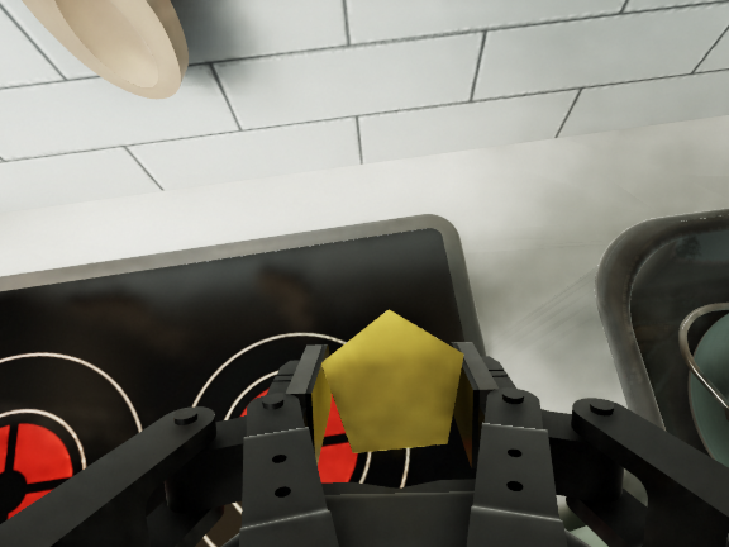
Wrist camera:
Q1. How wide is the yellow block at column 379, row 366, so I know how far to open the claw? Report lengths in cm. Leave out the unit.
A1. 3.6

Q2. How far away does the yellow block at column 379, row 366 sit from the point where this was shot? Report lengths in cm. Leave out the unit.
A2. 13.1

